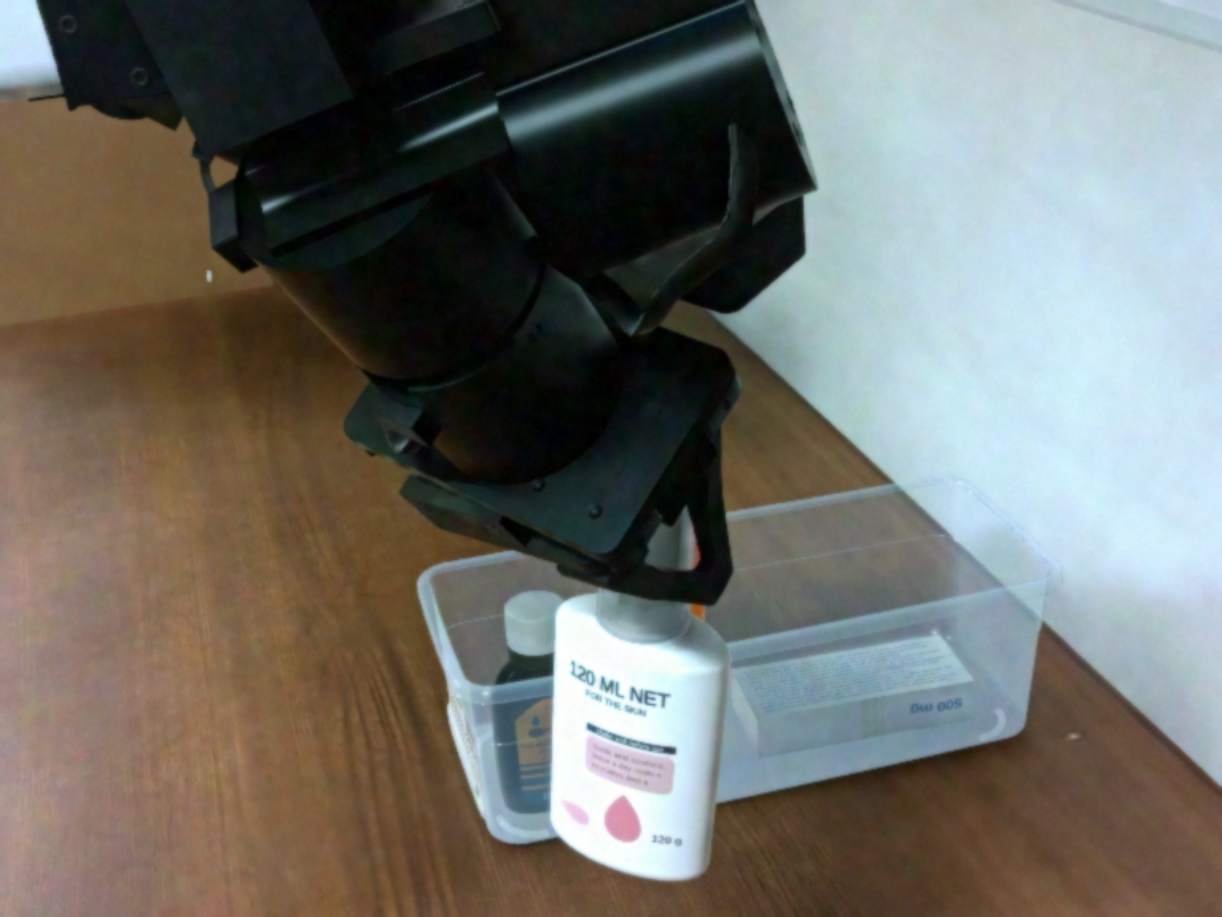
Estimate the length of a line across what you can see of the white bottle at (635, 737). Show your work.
Real size ≈ 6.1 cm
Opposite edges: (552, 729), (722, 747)
Size in the image = √((722 − 552)² + (747 − 729)²) = 171 px
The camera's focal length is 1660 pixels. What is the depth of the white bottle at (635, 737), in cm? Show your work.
Distance from the camera = focal length × real size / size in the image = 1660 × 6.1 / 171 = 59.2 cm
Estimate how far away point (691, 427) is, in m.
0.435
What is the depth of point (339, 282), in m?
0.366
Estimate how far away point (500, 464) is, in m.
0.437
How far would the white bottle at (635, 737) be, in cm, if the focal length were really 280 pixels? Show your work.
Distance from the camera = focal length × real size / size in the image = 280 × 6.1 / 171 = 10.0 cm
